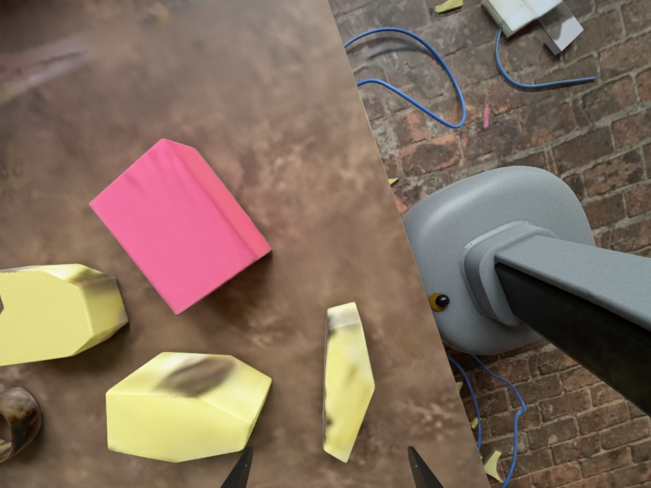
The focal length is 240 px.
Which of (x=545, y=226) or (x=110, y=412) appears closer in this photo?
(x=110, y=412)

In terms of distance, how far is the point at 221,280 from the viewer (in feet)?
0.502

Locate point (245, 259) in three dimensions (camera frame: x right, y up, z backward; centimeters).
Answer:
(-5.0, -1.0, -15.1)

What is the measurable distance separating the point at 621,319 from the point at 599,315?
0.94 inches

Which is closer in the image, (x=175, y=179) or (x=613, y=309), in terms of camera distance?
(x=175, y=179)

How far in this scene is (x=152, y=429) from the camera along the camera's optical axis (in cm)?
15.2

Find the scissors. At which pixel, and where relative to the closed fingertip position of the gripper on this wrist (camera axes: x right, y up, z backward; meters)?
(20, 424), offset (-0.243, -0.047, -0.076)

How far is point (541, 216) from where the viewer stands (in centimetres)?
68.0

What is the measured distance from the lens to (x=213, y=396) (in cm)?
15.5

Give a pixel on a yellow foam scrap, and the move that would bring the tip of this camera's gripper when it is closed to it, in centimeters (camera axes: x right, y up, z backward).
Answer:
(349,358), offset (1.4, 1.6, -5.4)

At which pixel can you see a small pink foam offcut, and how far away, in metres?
(212, 241), 0.150 metres

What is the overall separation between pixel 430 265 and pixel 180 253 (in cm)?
68.3

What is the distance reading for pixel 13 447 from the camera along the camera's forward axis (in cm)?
18.7

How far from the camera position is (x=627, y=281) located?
0.355m

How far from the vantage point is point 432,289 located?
0.714 m

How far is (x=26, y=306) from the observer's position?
0.544 ft

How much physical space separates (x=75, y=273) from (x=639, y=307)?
60.4cm

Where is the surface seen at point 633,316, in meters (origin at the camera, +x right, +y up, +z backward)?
(0.398, -0.093, -0.310)

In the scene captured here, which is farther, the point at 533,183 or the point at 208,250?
the point at 533,183

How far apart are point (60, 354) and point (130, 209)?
118 millimetres
